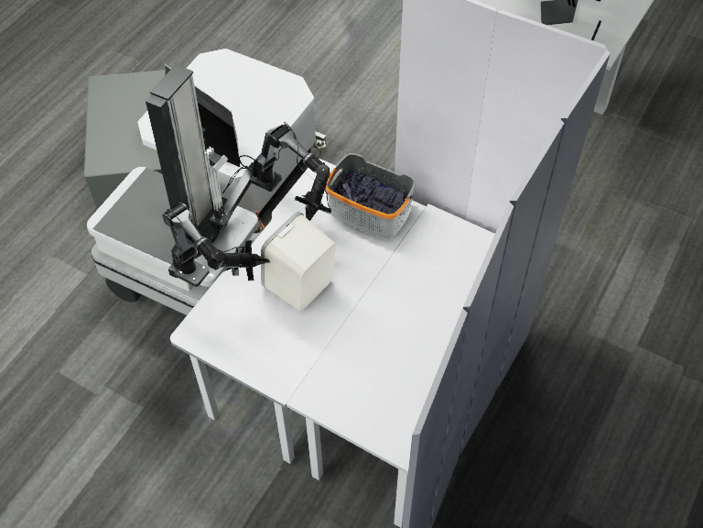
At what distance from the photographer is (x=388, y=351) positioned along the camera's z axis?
3792 mm

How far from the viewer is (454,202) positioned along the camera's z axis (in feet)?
13.758

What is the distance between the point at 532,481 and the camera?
423.8 cm

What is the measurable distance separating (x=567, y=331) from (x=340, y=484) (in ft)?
4.700

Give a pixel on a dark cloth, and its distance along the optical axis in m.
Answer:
[357,183], 4.235 m

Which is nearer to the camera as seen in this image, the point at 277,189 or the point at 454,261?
the point at 454,261

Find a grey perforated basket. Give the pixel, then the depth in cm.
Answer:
(383, 222), 402.7 cm

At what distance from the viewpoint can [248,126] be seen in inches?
192.02

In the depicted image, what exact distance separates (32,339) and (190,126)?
166.3 centimetres

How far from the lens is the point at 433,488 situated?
11.121 feet

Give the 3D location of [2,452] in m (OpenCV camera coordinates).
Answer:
(-1.664, 0.896, 4.343)

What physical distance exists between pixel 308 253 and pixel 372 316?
0.425 m

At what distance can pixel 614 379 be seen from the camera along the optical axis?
4.547 meters

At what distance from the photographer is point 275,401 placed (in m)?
3.682

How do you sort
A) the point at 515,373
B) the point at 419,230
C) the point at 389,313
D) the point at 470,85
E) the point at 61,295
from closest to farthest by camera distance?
the point at 470,85, the point at 389,313, the point at 419,230, the point at 515,373, the point at 61,295

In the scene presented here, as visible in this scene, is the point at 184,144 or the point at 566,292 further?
the point at 566,292

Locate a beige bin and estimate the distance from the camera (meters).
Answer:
(298, 270), 3.653 meters

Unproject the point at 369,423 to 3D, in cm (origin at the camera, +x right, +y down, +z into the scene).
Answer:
(7.1, 63.1, 360.1)

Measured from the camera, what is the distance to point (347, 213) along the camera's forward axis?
13.478 feet

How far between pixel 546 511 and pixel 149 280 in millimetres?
2156
